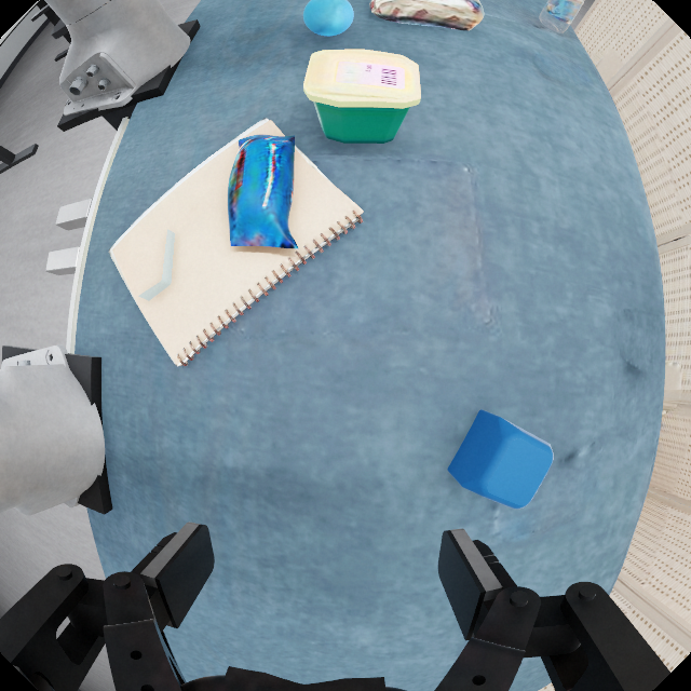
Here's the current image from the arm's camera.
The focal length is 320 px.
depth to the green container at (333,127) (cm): 24
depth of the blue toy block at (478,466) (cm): 21
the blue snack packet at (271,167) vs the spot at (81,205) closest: blue snack packet at (271,167)
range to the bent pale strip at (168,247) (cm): 24
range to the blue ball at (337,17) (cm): 23
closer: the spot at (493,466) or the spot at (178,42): spot at (493,466)
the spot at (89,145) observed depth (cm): 103
